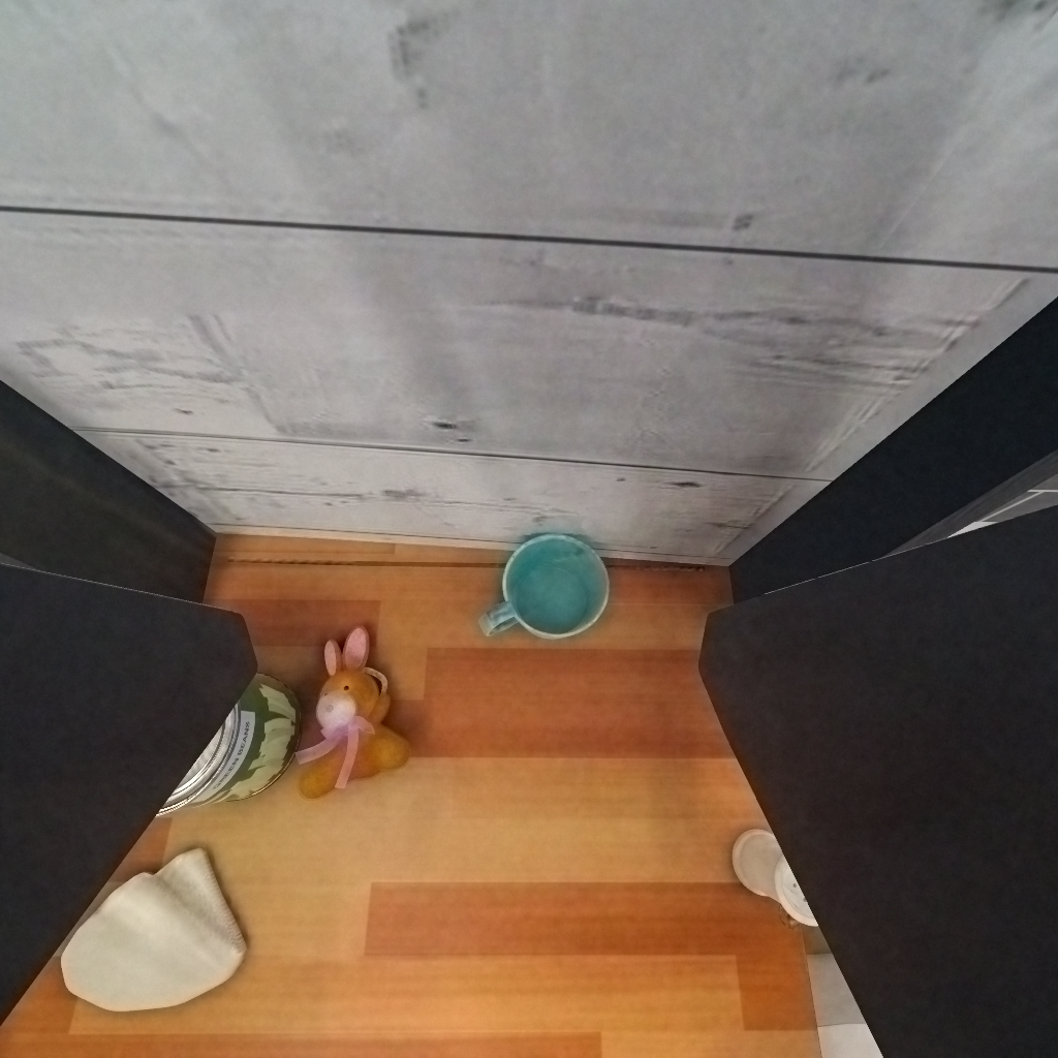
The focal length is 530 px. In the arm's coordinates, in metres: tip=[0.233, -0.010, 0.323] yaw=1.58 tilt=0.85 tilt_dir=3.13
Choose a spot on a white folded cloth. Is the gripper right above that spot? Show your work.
White folded cloth: pixel (151, 936)
Spot straight below the gripper: (504, 712)
Error right in the picture ≈ -0.169 m
Error up in the picture ≈ -0.101 m
Picture right, in the arm's axes = (cos(yaw), sin(yaw)) = (cos(1.58), sin(1.58)) = (-0.009, 1.000)
Picture up, in the arm's axes = (-sin(yaw), cos(yaw)) = (-1.000, -0.009)
Move = error right × picture right + error up × picture up = -0.169 × (-0.009, 1.000) + (-0.101) × (-1.000, -0.009) = (0.103, -0.168) m
Target = tip + move = (0.233, -0.010) + (0.103, -0.168) = (0.336, -0.178) m
Length of the move = √(0.103² + (-0.168)²) = 0.197 m
Lined up (within 0.02 m)? 0.197 ≥ 0.02, so no
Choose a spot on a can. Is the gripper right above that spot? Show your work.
Can: pixel (269, 745)
Spot straight below the gripper: (504, 712)
Error right in the picture ≈ -0.114 m
Error up in the picture ≈ -0.017 m
Picture right, in the arm's axes = (cos(yaw), sin(yaw)) = (cos(1.58), sin(1.58)) = (-0.009, 1.000)
Picture up, in the arm's axes = (-sin(yaw), cos(yaw)) = (-1.000, -0.009)
Move = error right × picture right + error up × picture up = -0.114 × (-0.009, 1.000) + (-0.017) × (-1.000, -0.009) = (0.018, -0.114) m
Target = tip + move = (0.233, -0.010) + (0.018, -0.114) = (0.251, -0.124) m
Length of the move = √(0.018² + (-0.114)²) = 0.115 m
Lined up (within 0.02 m)? 0.115 ≥ 0.02, so no
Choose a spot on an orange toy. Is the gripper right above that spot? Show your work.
Orange toy: pixel (365, 743)
Spot straight below the gripper: (504, 712)
Error right in the picture ≈ -0.071 m
Error up in the picture ≈ -0.016 m
Picture right, in the arm's axes = (cos(yaw), sin(yaw)) = (cos(1.58), sin(1.58)) = (-0.009, 1.000)
Picture up, in the arm's axes = (-sin(yaw), cos(yaw)) = (-1.000, -0.009)
Move = error right × picture right + error up × picture up = -0.071 × (-0.009, 1.000) + (-0.016) × (-1.000, -0.009) = (0.017, -0.071) m
Target = tip + move = (0.233, -0.010) + (0.017, -0.071) = (0.250, -0.081) m
Length of the move = √(0.017² + (-0.071)²) = 0.073 m
Lined up (within 0.02 m)? 0.073 ≥ 0.02, so no
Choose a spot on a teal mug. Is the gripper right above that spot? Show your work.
Teal mug: pixel (561, 580)
Spot straight below the gripper: (504, 712)
Error right in the picture ≈ 0.034 m
Error up in the picture ≈ 0.078 m
Picture right, in the arm's axes = (cos(yaw), sin(yaw)) = (cos(1.58), sin(1.58)) = (-0.009, 1.000)
Picture up, in the arm's axes = (-sin(yaw), cos(yaw)) = (-1.000, -0.009)
Move = error right × picture right + error up × picture up = 0.034 × (-0.009, 1.000) + 0.078 × (-1.000, -0.009) = (-0.078, 0.033) m
Target = tip + move = (0.233, -0.010) + (-0.078, 0.033) = (0.155, 0.023) m
Length of the move = √((-0.078)² + 0.033²) = 0.085 m
Lined up (within 0.02 m)? 0.085 ≥ 0.02, so no
